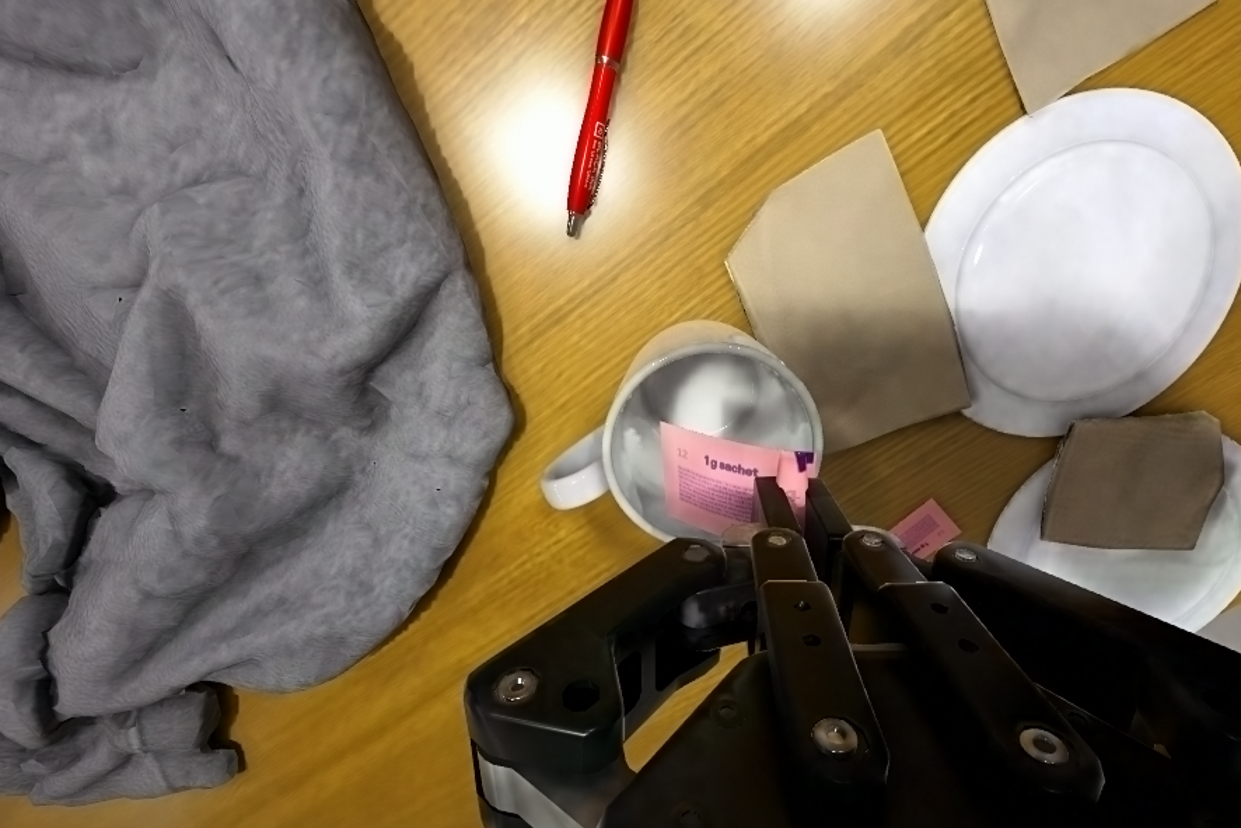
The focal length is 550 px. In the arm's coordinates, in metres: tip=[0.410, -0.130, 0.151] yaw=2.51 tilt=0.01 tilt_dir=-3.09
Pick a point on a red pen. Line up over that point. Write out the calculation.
Red pen: pixel (598, 123)
Spot straight below the gripper: (731, 380)
Error right in the picture ~ -0.075 m
Error up in the picture ~ 0.132 m
Picture right, in the arm's axes = (cos(yaw), sin(yaw)) = (cos(2.51), sin(2.51)) = (-0.807, 0.590)
Picture up, in the arm's axes = (-sin(yaw), cos(yaw)) = (-0.590, -0.807)
Move = error right * picture right + error up * picture up = -0.075 * (-0.807, 0.590) + 0.132 * (-0.590, -0.807) = (-0.017, -0.151) m
New position = tip + move = (0.410, -0.130) + (-0.017, -0.151) = (0.393, -0.281) m
Distance to move = sqrt((-0.017)**2 + (-0.151)**2) = 0.152 m
Already lined up (within 0.02 m)? 0.152 >= 0.02, so no
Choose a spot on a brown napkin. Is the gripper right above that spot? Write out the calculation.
Brown napkin: pixel (1098, 461)
Spot straight below the gripper: (731, 380)
Error right in the picture ~ 0.232 m
Error up in the picture ~ -0.048 m
Picture right, in the arm's axes = (cos(yaw), sin(yaw)) = (cos(2.51), sin(2.51)) = (-0.807, 0.590)
Picture up, in the arm's axes = (-sin(yaw), cos(yaw)) = (-0.590, -0.807)
Move = error right * picture right + error up * picture up = 0.232 * (-0.807, 0.590) + (-0.048) * (-0.590, -0.807) = (-0.159, 0.176) m
New position = tip + move = (0.410, -0.130) + (-0.159, 0.176) = (0.251, 0.046) m
Distance to move = sqrt((-0.159)**2 + 0.176**2) = 0.237 m
Lined up (within 0.02 m)? 0.237 >= 0.02, so no
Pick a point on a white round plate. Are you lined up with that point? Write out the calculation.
White round plate: pixel (1080, 201)
Spot straight below the gripper: (731, 380)
Error right in the picture ~ 0.181 m
Error up in the picture ~ 0.100 m
Picture right, in the arm's axes = (cos(yaw), sin(yaw)) = (cos(2.51), sin(2.51)) = (-0.807, 0.590)
Picture up, in the arm's axes = (-sin(yaw), cos(yaw)) = (-0.590, -0.807)
Move = error right * picture right + error up * picture up = 0.181 * (-0.807, 0.590) + 0.100 * (-0.590, -0.807) = (-0.205, 0.026) m
New position = tip + move = (0.410, -0.130) + (-0.205, 0.026) = (0.205, -0.104) m
Distance to move = sqrt((-0.205)**2 + 0.026**2) = 0.207 m
Lined up (within 0.02 m)? 0.207 >= 0.02, so no
